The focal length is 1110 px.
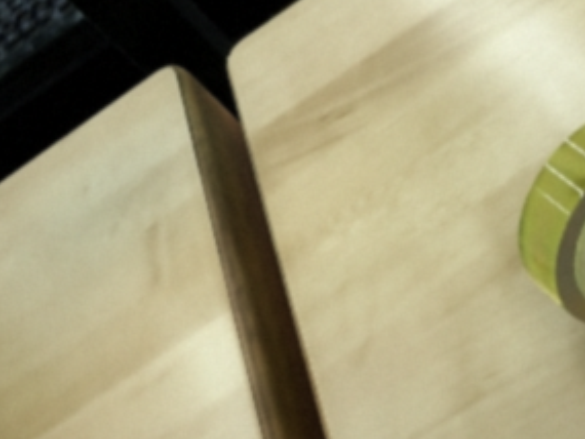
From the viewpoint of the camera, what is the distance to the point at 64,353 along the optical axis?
350 mm

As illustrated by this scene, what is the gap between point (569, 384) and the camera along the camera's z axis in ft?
0.79

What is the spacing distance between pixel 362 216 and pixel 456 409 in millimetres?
71

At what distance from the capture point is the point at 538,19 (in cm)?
30.9

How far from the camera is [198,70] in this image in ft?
3.15

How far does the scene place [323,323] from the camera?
0.964ft

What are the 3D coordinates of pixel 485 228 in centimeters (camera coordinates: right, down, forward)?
(4.9, 0.2, 27.8)

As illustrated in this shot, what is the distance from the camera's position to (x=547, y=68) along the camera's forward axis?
0.30m

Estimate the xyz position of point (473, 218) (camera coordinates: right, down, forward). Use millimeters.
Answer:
(46, 0, 283)

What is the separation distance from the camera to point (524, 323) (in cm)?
25.6

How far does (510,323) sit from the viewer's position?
0.26 metres

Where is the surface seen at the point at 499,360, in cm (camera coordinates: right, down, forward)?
(4.8, 3.2, 25.5)

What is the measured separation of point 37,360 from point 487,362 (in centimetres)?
15.9

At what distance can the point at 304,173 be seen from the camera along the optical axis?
0.33 metres
